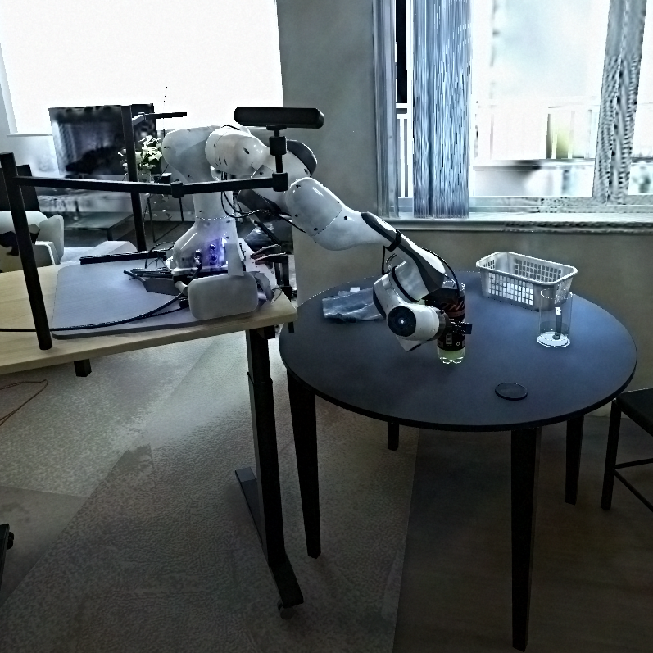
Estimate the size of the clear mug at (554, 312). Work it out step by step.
Actual size: about 17.2 cm
Edge pixels: (553, 347), (555, 288)
Apparent size = sqrt((555 - 553)^2 + (347 - 288)^2) = 59 px
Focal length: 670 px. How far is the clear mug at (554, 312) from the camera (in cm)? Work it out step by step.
Distance from the camera = focal length * actual size / apparent size = 670 * 17.2 / 59 = 195.3 cm
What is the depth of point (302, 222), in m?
1.51
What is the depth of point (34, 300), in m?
1.53
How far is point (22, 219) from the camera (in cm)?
147.1
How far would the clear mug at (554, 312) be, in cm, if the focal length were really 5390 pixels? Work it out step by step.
Distance from the camera = focal length * actual size / apparent size = 5390 * 17.2 / 59 = 1571.3 cm
